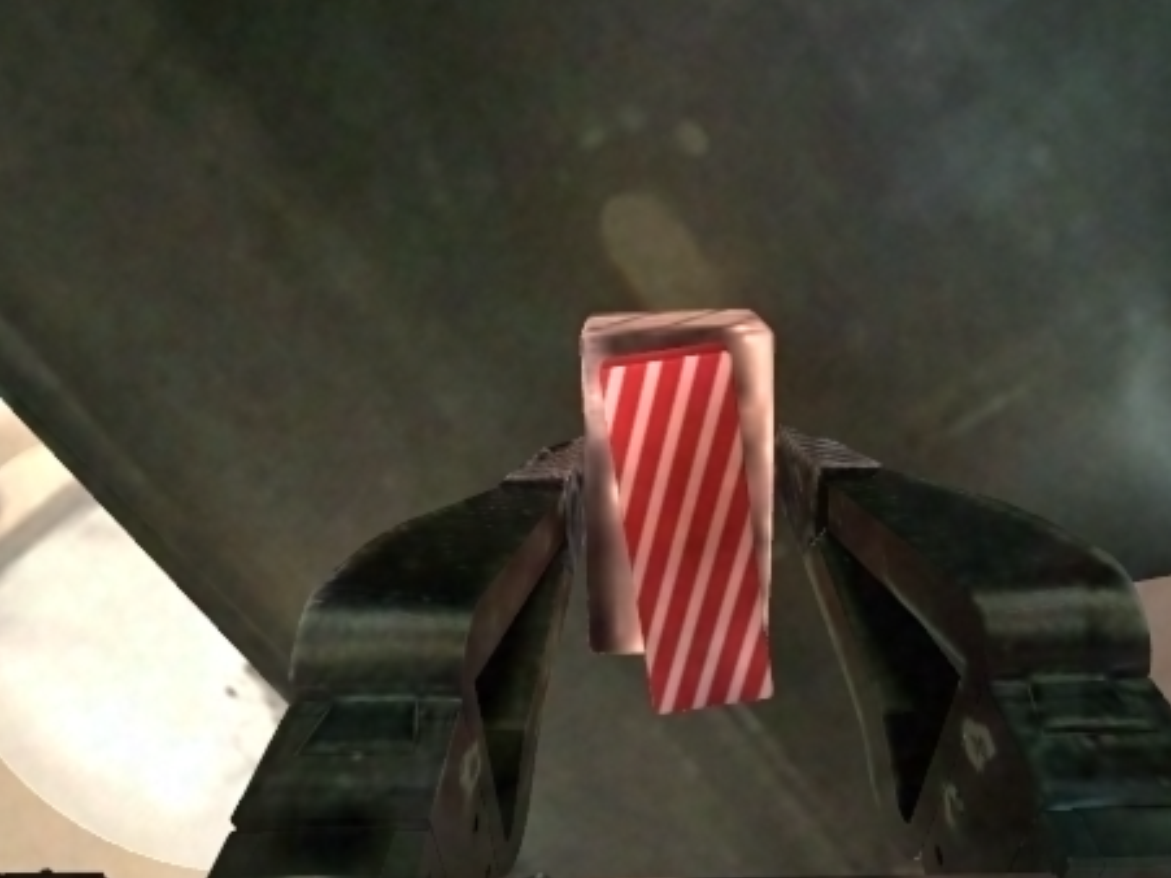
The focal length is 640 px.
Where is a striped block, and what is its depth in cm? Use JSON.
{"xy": [704, 554], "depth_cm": 12.1}
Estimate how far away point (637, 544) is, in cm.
12.0
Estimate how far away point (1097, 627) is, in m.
0.072
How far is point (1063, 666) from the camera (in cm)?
7.2
